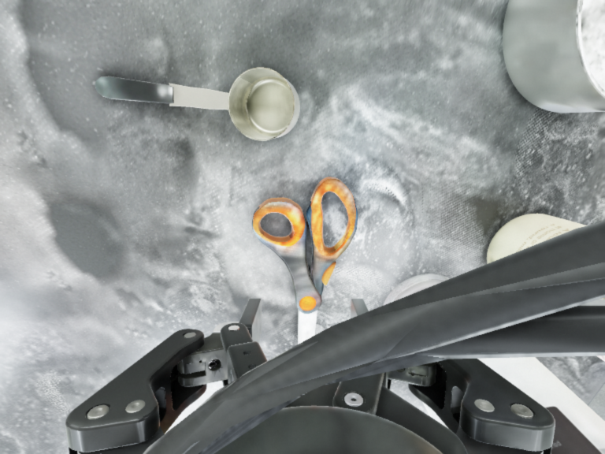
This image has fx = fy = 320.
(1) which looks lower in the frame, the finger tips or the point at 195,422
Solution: The point at 195,422 is lower in the frame.
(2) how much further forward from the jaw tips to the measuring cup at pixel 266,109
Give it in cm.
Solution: About 4.3 cm along the axis.
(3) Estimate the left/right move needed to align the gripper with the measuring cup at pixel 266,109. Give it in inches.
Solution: 1.0 in left to line up with the measuring cup at pixel 266,109.
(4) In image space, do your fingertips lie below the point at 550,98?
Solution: Yes.
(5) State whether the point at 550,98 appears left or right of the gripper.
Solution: Right, no doubt.
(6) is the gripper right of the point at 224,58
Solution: Yes.
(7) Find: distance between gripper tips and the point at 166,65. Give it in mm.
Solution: 182 mm in a straight line.
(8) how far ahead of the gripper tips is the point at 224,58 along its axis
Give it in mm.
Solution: Looks like 41 mm.
